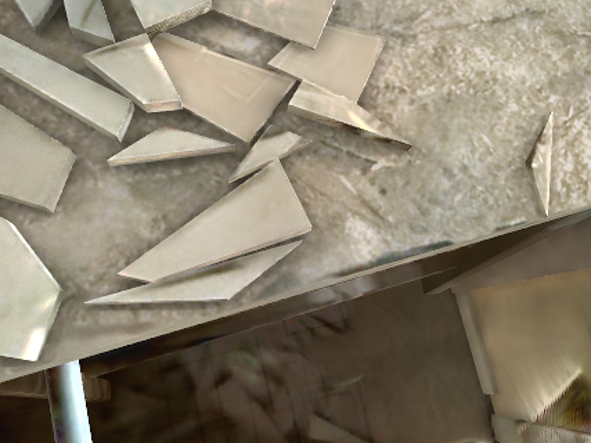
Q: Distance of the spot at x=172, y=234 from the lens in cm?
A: 36.9 centimeters
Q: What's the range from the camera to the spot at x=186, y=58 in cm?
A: 41.5 centimeters
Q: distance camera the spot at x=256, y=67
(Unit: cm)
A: 41.9 centimeters
